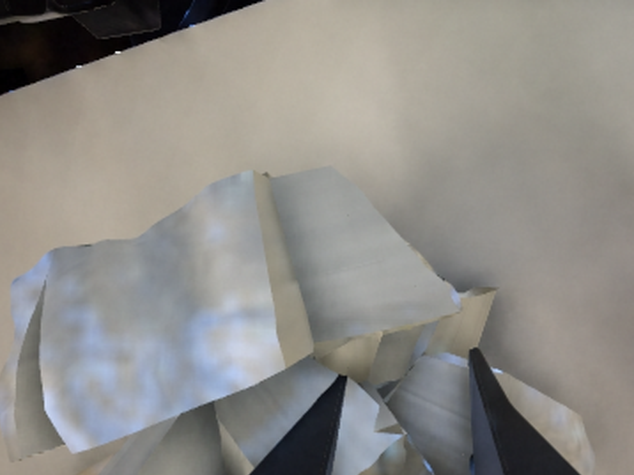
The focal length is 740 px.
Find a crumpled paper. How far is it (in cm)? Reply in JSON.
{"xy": [231, 348], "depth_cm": 14.4}
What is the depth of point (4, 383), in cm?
14.7
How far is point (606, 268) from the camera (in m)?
0.221
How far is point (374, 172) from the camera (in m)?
0.246
